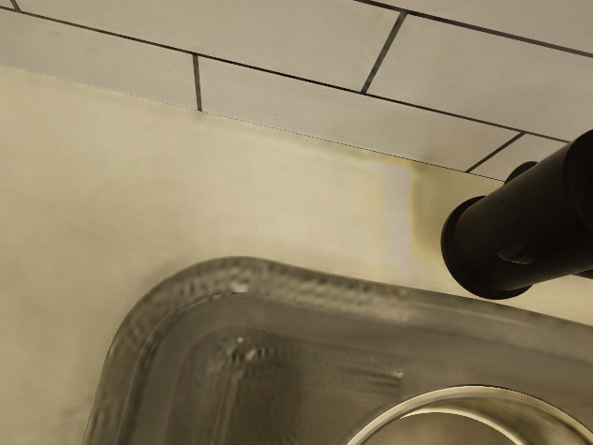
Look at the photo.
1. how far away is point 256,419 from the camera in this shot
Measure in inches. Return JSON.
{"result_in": 8.6}
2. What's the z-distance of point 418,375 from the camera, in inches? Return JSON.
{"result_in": 8.9}
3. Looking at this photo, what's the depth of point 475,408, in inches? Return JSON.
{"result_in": 6.4}
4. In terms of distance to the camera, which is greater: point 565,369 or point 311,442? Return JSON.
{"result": "point 311,442"}
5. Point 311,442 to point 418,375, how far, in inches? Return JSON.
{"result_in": 2.1}
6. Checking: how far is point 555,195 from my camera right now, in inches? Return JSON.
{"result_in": 4.8}
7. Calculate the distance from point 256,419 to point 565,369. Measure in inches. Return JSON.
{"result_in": 4.8}
